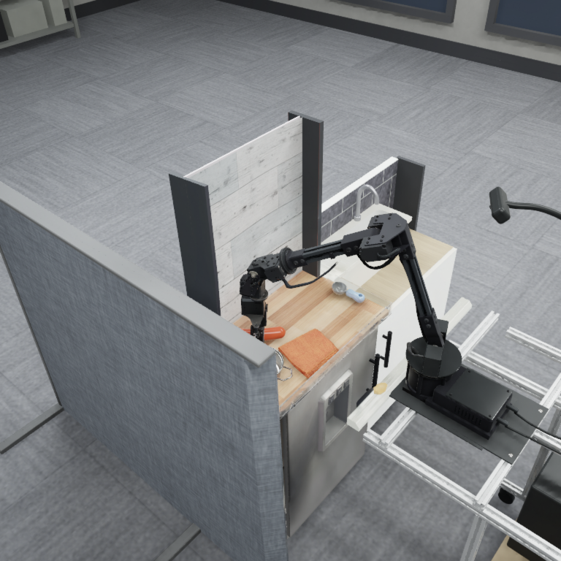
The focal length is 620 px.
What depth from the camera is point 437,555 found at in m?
1.590

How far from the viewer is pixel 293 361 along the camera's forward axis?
1.301 meters

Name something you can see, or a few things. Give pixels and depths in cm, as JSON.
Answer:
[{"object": "orange folded cloth", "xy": [301, 348], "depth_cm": 133.1}]

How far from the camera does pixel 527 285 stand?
94.92 inches

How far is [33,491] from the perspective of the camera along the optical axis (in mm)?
1761

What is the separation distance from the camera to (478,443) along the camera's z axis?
1.136 metres

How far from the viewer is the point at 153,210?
2.896m

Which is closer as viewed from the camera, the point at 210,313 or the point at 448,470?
the point at 210,313

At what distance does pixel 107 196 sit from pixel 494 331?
1.888 m

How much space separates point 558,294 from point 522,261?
21.8cm

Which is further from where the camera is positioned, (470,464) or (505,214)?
(470,464)

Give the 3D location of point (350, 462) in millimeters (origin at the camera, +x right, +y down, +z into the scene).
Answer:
(198, 513, 1735)

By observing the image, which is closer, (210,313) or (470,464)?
(210,313)

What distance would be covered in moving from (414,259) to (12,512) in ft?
4.451

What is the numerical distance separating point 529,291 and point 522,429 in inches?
53.11

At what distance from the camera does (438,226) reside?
8.982 feet

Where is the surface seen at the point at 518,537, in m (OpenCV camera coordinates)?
(0.396, 0.427, 1.026)

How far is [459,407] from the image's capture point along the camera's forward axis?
1.146m
